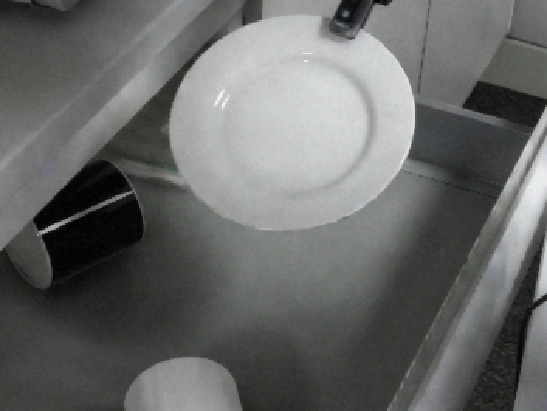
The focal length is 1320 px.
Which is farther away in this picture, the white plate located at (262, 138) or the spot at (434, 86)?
the spot at (434, 86)
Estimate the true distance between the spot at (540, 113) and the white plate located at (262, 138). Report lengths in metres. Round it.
1.68 m
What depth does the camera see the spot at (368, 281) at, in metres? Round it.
1.14 m
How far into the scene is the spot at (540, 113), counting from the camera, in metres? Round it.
2.60 m
